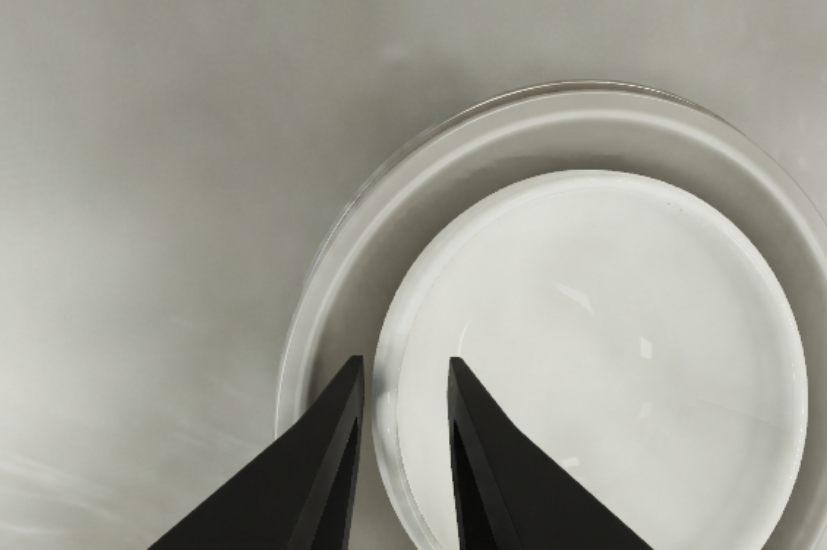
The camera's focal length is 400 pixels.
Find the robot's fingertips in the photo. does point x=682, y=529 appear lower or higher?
lower
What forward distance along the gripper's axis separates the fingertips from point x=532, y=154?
0.039 m
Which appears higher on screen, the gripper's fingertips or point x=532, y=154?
point x=532, y=154
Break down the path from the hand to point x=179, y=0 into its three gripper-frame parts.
0.080 m left, then 0.093 m up, then 0.081 m forward
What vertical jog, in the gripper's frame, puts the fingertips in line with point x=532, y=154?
0.050 m up
